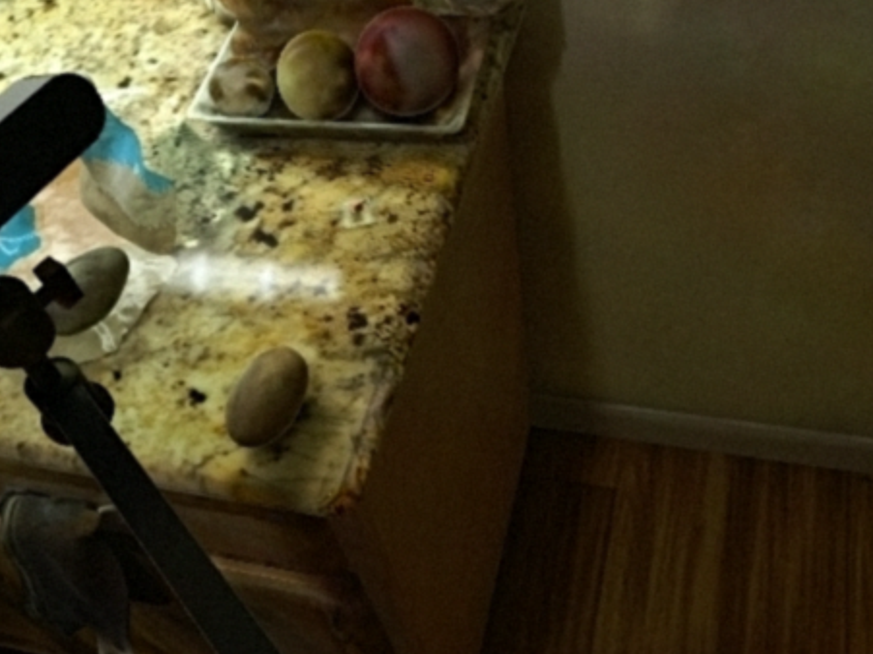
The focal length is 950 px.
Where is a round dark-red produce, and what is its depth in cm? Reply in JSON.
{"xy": [395, 51], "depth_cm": 83.7}
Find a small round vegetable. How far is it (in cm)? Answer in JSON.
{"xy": [246, 97], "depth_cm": 89.5}
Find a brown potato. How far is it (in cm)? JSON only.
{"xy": [260, 405], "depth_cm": 68.6}
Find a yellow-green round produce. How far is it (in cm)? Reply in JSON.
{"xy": [314, 89], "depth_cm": 86.5}
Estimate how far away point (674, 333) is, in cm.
147.0
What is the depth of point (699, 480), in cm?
165.3
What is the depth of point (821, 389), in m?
1.492
